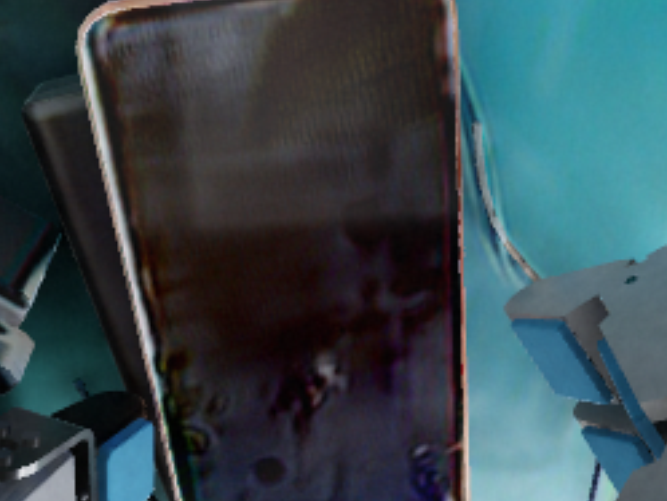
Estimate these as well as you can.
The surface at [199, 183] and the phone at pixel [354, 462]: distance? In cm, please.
Around 8.1 cm, point to point.

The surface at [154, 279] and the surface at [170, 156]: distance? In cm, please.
Around 2.8 cm, point to point.

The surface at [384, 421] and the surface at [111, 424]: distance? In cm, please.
Around 6.6 cm, point to point.

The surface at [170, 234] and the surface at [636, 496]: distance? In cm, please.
Around 11.0 cm, point to point.

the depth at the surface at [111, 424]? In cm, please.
I'd estimate 18.6 cm.

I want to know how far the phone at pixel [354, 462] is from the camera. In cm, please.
21.0 cm, roughly.

